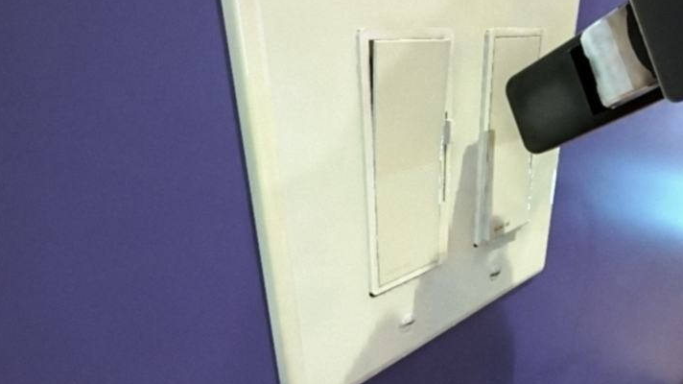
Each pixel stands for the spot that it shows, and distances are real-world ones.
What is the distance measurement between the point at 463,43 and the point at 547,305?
0.472 feet

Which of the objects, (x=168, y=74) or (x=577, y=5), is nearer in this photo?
(x=168, y=74)

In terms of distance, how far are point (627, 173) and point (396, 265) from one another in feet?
0.583

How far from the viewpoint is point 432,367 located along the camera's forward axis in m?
0.158

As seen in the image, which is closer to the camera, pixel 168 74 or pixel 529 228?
pixel 168 74

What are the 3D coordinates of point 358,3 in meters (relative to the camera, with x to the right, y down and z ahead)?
(0.005, -0.039, 0.102)

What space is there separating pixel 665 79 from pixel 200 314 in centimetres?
9.9

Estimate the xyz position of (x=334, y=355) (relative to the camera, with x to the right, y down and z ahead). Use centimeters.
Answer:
(-0.1, 4.5, 11.8)

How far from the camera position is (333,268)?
4.41 inches

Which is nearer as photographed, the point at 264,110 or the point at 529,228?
the point at 264,110

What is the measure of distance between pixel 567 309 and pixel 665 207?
129 mm

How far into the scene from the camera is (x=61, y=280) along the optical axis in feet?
0.276

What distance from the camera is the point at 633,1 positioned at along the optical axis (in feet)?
0.237

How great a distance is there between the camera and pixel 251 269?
10.6 centimetres

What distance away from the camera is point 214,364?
10.5 cm

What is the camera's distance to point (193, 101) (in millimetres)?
92

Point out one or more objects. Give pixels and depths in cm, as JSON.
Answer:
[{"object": "light switch", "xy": [412, 121], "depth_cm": 11.4}]

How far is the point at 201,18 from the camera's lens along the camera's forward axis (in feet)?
0.295
